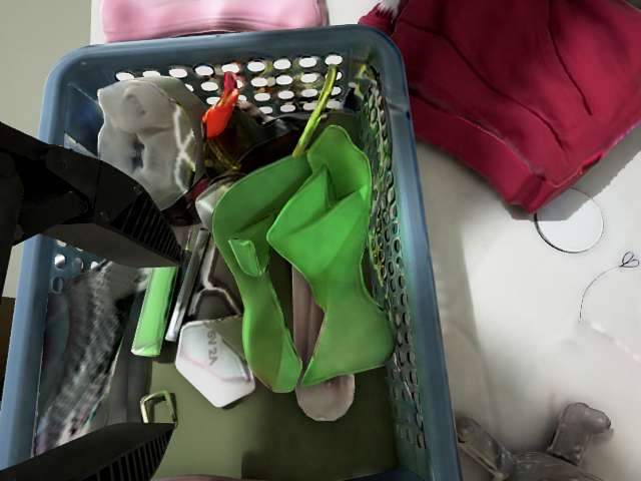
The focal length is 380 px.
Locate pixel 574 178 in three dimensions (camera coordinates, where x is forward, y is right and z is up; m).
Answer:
(0.265, 0.178, 0.043)

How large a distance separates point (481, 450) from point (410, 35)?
281 millimetres

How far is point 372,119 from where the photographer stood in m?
0.253

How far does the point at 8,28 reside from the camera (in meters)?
1.105

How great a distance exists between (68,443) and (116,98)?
6.75 inches

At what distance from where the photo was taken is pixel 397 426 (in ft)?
0.728

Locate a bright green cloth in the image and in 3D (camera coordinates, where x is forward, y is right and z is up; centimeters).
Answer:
(321, 200), at (20.6, 0.0, 2.2)

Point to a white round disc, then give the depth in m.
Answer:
(567, 223), 0.283 m

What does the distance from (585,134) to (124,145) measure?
0.999 feet

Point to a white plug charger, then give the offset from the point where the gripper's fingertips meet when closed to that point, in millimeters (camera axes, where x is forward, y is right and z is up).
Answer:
(214, 353), offset (50, 11, -21)

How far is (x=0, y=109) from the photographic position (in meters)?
1.040

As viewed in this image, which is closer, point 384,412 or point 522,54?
point 384,412

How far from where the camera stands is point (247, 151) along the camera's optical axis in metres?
0.247

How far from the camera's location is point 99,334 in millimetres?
224

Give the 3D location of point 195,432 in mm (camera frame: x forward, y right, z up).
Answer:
(228, -75, -116)

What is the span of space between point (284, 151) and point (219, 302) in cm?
10.9

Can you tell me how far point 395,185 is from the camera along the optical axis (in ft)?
0.717

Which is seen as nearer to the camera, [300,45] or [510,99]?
[300,45]

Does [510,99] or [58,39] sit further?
[58,39]

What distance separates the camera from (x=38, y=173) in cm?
10.7
